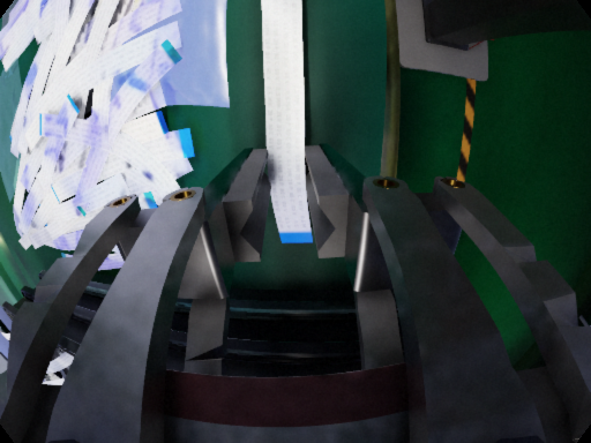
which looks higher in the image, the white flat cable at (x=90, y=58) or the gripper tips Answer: the white flat cable at (x=90, y=58)
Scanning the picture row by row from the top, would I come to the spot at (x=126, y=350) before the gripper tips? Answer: no
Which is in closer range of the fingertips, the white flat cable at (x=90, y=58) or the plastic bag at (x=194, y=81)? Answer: the plastic bag
